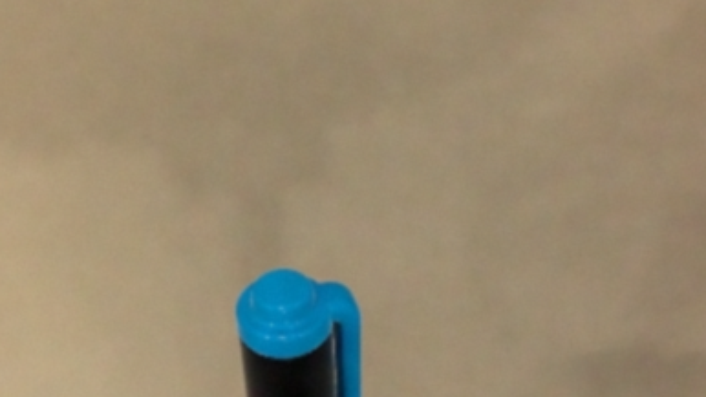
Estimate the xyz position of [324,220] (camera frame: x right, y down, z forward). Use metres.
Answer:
(-0.006, 0.005, 0.243)

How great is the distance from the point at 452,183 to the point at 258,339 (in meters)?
0.127

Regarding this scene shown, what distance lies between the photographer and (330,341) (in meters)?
0.124

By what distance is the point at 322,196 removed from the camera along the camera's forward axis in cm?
24.0

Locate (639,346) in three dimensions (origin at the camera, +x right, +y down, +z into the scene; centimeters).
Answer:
(6.5, 3.4, 27.4)

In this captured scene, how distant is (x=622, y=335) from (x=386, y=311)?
0.182 ft

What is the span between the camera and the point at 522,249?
0.254 meters

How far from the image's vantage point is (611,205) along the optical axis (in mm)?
250

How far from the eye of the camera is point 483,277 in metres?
0.257

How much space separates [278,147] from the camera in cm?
23.1

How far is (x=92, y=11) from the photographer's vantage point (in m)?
0.210

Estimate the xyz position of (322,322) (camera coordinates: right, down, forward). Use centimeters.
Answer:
(-0.3, 1.3, 12.1)

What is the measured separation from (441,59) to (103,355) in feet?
0.327

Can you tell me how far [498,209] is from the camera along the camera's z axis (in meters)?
0.247

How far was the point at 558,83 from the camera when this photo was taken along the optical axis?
0.231 meters
